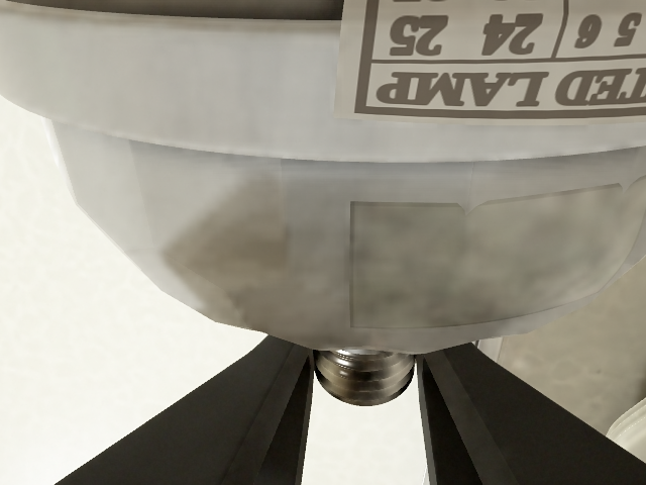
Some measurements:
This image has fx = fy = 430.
Between point (601,393) and point (252,28), which is at greater depth?
=> Point (601,393).
Estimate the distance between the camera and point (613,465).
=> 48 millimeters.
camera to point (489,345) distance pls
=> 191 millimeters.
I want to know how far point (303,6) is from the camera.
=> 24 millimeters.
Please tell me the depth of point (544,361) as seen from the camera.
=> 189 millimeters.
Report the depth value at point (537,442).
=> 53 millimeters.
How far are point (613,465) and point (537,442) from each other?
=> 8 millimeters.
